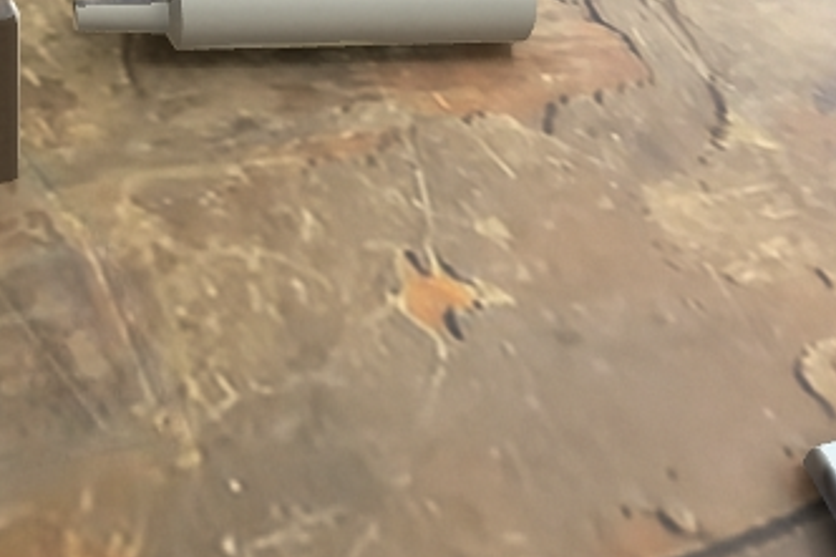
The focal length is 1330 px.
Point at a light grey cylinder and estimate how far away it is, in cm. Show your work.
Pixel: (441, 3)
Edges: (73, 14), (536, 7)
Size in pixels = sqrt((536 - 73)**2 + (14 - 7)**2) = 463 px
Real size ~ 11.5 cm
Depth = focal length * real size / size in pixels = 1330 * 11.5 / 463 = 33.0 cm
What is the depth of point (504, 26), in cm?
34.5
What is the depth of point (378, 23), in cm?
33.0
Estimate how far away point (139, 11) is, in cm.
31.0
